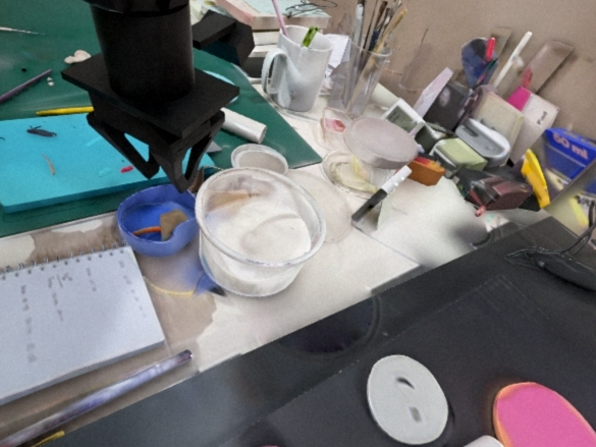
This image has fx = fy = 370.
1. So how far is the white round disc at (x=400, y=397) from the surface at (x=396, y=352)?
3.9 centimeters.
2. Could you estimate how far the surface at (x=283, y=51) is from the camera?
53.2 centimeters.
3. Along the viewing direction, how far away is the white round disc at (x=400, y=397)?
27.6 centimeters.
